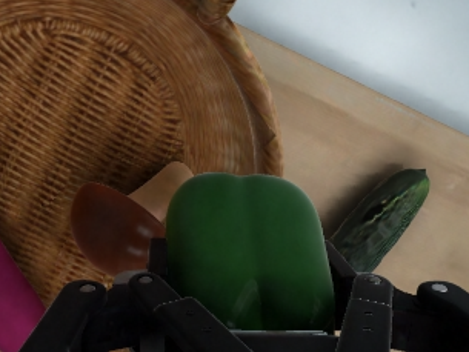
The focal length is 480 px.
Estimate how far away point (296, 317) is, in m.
0.149
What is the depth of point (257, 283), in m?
0.157
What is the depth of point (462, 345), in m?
0.152
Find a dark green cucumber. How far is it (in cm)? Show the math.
Location: (379, 222)
Opposite edges: (363, 198), (404, 231)
Size in pixels = √((404 - 363)² + (231 - 198)²) = 53 px
Real size ≈ 3.4 cm
Distance from the camera = focal length × real size / size in pixels = 480 × 3.4 / 53 = 30.8 cm
